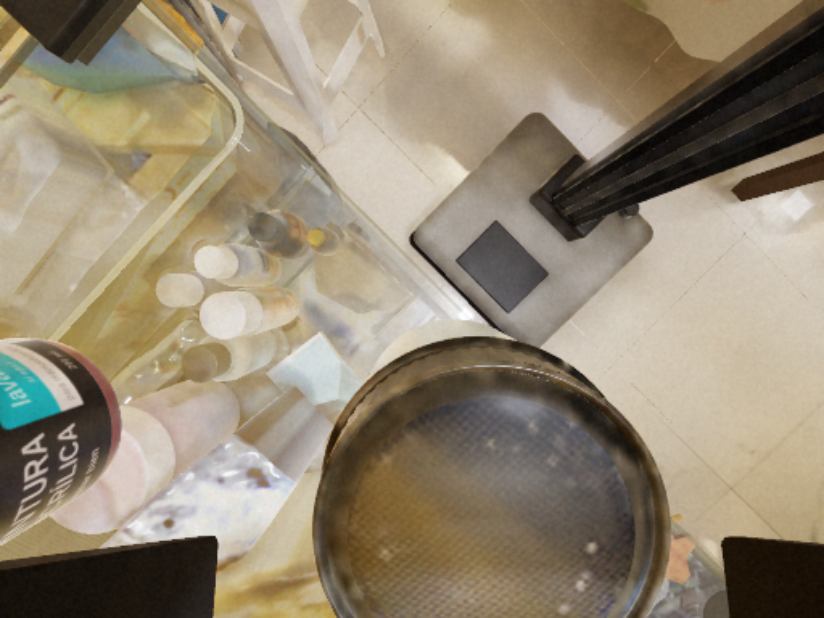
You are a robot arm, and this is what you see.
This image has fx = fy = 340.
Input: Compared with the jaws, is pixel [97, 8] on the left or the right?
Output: left
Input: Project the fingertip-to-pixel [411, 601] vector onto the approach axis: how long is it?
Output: 7 mm
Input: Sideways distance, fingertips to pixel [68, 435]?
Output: left: 126 mm
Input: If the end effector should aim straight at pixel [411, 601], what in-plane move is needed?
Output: left: 10 mm / down: 8 mm
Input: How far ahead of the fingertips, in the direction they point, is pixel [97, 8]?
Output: 50 mm
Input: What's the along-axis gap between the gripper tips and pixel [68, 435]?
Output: 57 mm
